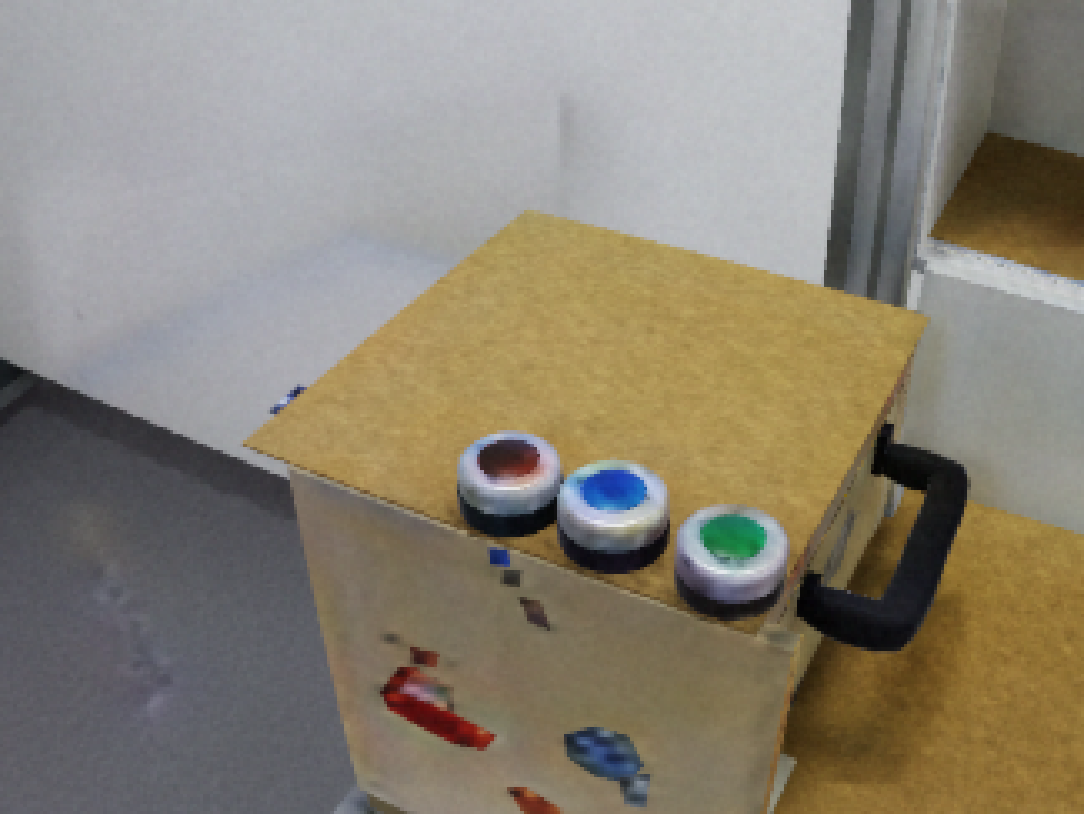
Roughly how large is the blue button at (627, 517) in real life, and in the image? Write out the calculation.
True span ≈ 7.0 cm
Opposite edges: (557, 517), (670, 517)
Span in the image = 670 − 557 = 113 px
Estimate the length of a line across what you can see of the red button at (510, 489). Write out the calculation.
True span ≈ 7.3 cm
Opposite edges: (510, 431), (510, 537)
Span in the image = 537 − 431 = 106 px
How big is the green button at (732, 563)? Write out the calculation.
True span ≈ 7.3 cm
Opposite edges: (732, 504), (732, 619)
Span in the image = 619 − 504 = 115 px
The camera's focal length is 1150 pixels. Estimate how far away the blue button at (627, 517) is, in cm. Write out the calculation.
Distance = focal length × true span / span in the image = 1150 × 7.0 / 113 = 71.2 cm
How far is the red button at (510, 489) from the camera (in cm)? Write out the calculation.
Distance = focal length × true span / span in the image = 1150 × 7.3 / 106 = 79.2 cm
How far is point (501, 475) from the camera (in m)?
0.734
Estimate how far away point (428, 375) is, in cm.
89.4
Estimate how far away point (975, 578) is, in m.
1.020
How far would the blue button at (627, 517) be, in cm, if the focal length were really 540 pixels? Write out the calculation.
Distance = focal length × true span / span in the image = 540 × 7.0 / 113 = 33.5 cm
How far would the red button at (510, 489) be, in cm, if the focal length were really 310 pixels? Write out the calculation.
Distance = focal length × true span / span in the image = 310 × 7.3 / 106 = 21.3 cm
